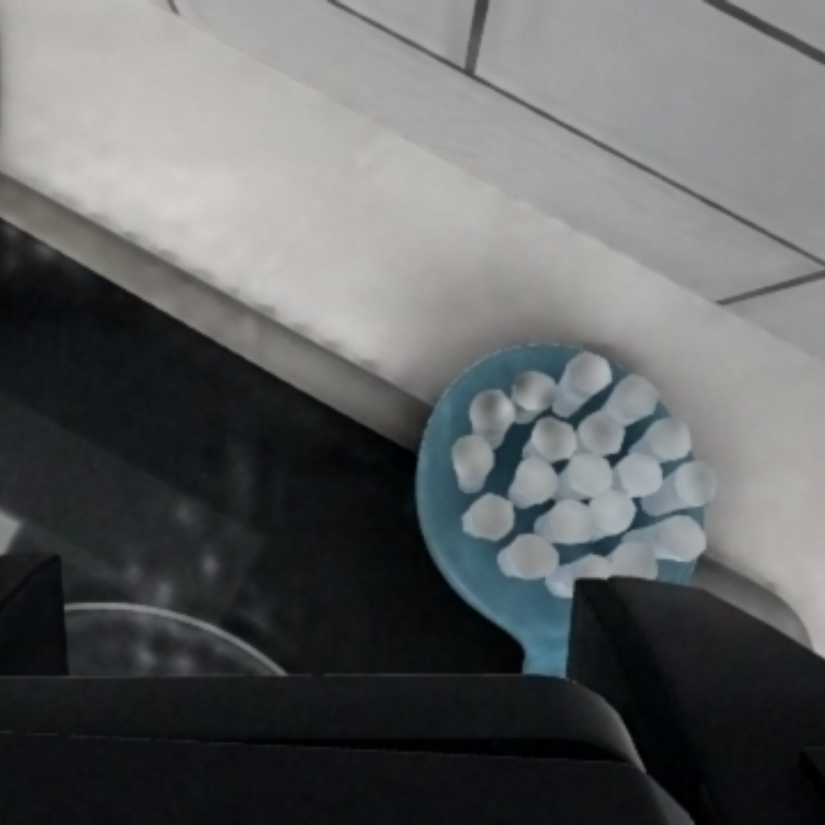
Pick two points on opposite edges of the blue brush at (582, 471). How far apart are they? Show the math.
True size ~ 4.2 cm
Edge pixels: (444, 578), (665, 408)
Size in the image = sqrt((665 - 444)**2 + (578 - 408)**2) = 279 px
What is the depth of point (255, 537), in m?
0.14
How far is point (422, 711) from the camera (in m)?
0.02
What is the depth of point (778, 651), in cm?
7.1
